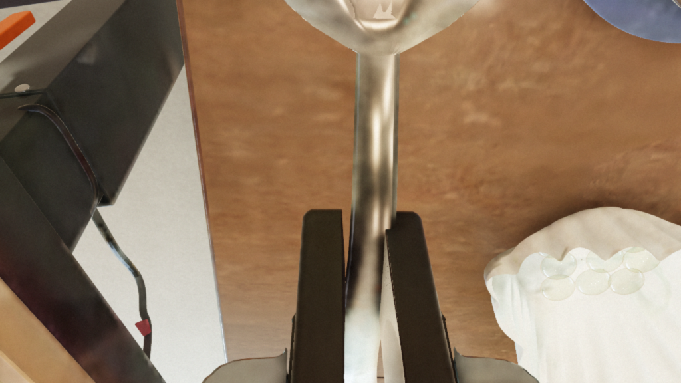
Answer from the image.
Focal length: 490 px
the translucent round bead @ column 565, row 288 z-depth: 26.0cm
pixel column 116, row 320 camera depth: 38.4cm
depth to pixel column 603, row 46: 18.3cm
